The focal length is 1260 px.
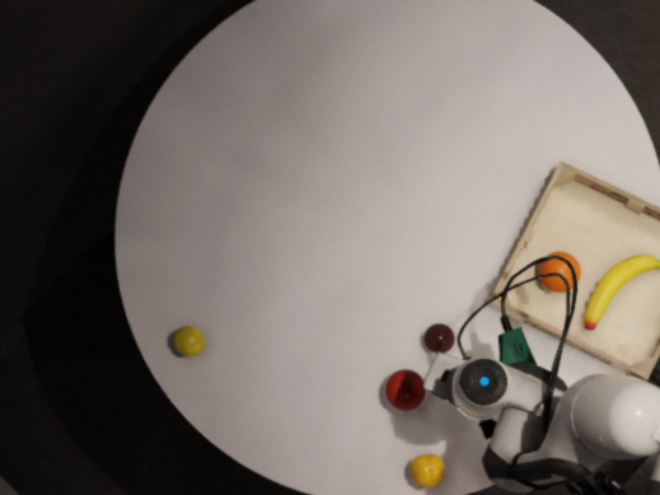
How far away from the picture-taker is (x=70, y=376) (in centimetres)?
303.3

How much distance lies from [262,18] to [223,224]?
401 millimetres

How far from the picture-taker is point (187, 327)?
7.302ft

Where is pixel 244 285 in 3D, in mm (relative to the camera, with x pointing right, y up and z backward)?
(-154, -69, -2274)

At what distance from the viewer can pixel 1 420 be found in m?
3.03

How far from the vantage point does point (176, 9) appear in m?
2.51

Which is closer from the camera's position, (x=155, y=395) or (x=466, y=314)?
(x=466, y=314)

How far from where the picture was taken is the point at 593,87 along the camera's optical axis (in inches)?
90.16

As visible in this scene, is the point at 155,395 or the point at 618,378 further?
the point at 155,395

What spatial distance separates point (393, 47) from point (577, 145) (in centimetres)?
38.5

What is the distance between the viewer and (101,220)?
118.44 inches

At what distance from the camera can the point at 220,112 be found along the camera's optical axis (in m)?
2.34

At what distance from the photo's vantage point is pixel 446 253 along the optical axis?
225.3 cm

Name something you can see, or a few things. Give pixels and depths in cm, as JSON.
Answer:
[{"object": "large red fruit", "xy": [406, 400], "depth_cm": 214.4}, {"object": "plum", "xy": [441, 342], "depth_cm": 217.7}, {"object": "yellow banana", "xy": [649, 262], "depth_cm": 218.2}, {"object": "small yellow fruit", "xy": [186, 335], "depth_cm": 221.2}]

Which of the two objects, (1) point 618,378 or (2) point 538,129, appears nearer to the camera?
(1) point 618,378

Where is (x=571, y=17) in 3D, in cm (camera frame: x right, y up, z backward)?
(59.6, 56.8, -310.3)

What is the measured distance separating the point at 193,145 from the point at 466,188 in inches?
20.01

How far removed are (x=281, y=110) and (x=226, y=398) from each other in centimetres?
54.0
